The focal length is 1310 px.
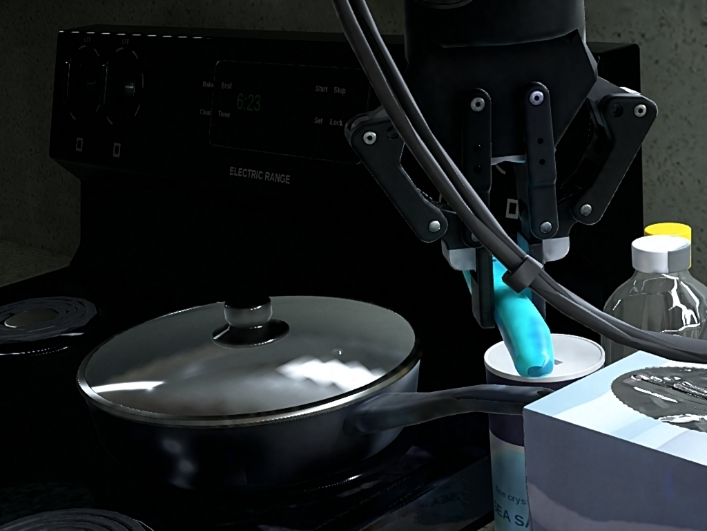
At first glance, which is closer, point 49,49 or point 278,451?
point 278,451

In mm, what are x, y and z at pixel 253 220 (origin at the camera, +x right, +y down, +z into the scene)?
(-104, -47, 1375)

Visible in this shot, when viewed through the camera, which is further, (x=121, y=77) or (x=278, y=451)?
(x=121, y=77)

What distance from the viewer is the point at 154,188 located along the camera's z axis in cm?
146.9

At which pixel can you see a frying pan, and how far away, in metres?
(279, 448), 0.924 metres

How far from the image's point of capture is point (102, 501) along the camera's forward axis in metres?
0.992

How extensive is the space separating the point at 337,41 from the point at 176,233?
0.350 m

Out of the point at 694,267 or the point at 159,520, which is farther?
the point at 694,267

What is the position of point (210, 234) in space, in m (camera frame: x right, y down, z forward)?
(-0.156, -0.033, 1.428)

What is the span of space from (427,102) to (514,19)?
2.12 inches

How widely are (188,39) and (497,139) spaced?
0.872 meters

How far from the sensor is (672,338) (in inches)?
16.37

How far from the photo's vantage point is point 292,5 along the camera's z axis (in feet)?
4.582

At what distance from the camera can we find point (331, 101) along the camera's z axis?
122.4cm

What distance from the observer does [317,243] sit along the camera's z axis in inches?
51.53

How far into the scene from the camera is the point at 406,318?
1.076 m

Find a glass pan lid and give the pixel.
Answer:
[134, 375]

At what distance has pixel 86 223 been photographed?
1.594 metres

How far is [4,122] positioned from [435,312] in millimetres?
922
